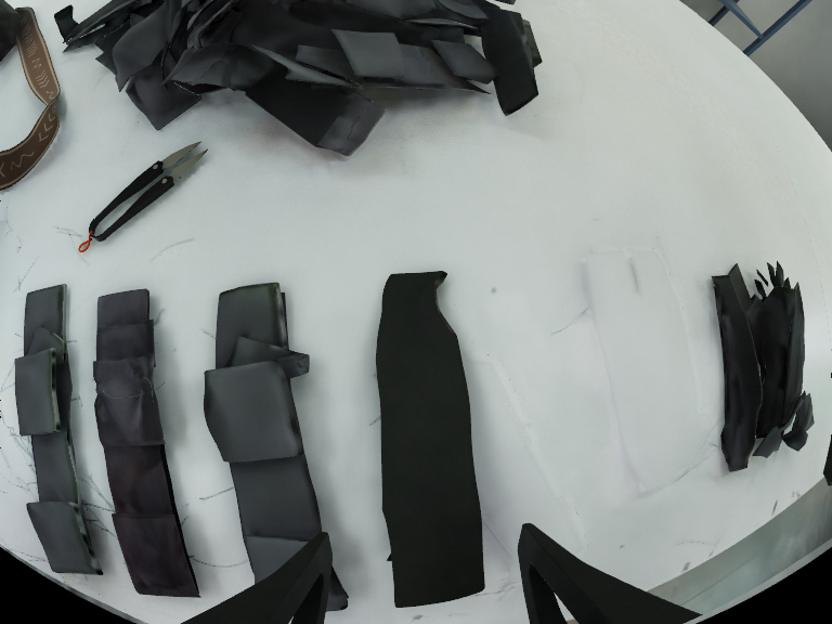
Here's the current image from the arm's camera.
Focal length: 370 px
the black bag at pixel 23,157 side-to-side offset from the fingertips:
34.1 cm left.
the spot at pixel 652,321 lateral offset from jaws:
20.3 cm right.
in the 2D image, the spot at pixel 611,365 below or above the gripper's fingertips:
Above.
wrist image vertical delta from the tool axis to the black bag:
19.4 cm up.
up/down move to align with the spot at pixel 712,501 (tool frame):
14.0 cm down.
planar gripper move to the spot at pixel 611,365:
14.8 cm right; 0.5 cm up.
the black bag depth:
17.2 cm.
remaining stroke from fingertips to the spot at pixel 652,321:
18.1 cm.
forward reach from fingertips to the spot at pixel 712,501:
12.1 cm.
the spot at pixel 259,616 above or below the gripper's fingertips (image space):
Below.
